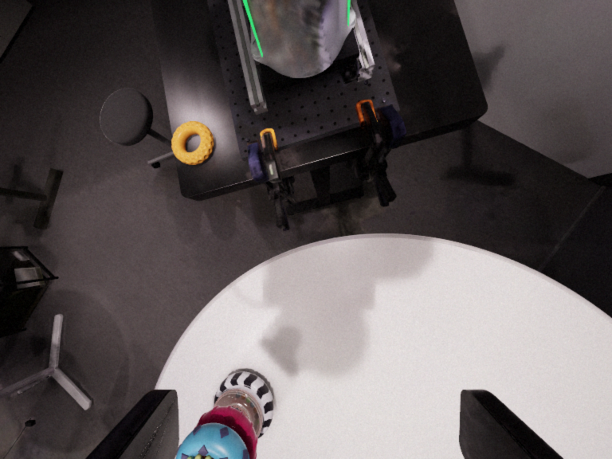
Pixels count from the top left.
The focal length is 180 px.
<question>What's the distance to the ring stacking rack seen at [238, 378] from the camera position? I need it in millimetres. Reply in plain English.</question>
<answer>Approximately 302 millimetres.</answer>
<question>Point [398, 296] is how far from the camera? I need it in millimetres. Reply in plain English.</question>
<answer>About 298 millimetres from the camera.</answer>
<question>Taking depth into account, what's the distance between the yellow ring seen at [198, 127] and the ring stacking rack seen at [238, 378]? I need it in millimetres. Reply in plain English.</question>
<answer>Close to 468 millimetres.</answer>
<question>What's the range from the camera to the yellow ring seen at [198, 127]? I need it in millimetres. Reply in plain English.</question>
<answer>Estimated at 358 millimetres.</answer>
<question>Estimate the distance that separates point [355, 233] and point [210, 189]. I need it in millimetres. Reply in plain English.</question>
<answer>Straight line: 1144 millimetres.</answer>
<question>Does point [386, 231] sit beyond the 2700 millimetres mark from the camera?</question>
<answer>no</answer>
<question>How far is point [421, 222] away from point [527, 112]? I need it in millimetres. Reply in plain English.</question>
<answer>I'd say 856 millimetres.</answer>
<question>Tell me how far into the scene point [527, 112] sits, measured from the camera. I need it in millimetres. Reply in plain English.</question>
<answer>1083 millimetres from the camera.</answer>
